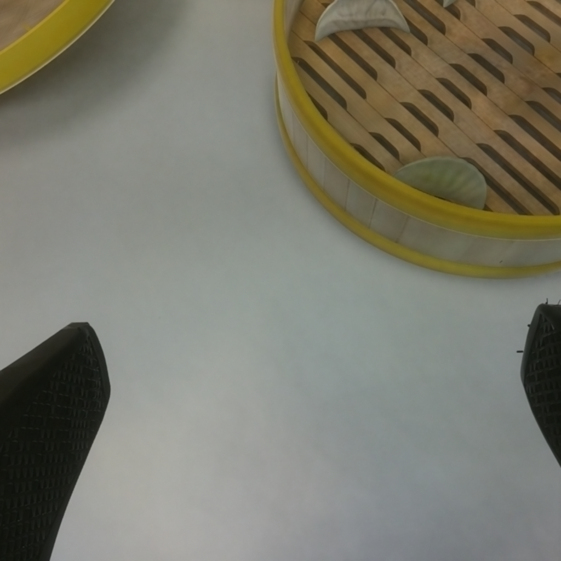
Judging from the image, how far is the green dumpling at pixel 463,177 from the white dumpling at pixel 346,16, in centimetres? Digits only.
12.8
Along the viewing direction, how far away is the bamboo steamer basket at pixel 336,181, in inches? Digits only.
11.1
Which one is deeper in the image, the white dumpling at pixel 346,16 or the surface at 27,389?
white dumpling at pixel 346,16
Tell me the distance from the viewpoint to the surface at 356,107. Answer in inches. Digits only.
12.4
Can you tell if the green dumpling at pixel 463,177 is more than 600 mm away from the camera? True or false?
False
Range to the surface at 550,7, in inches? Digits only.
12.9
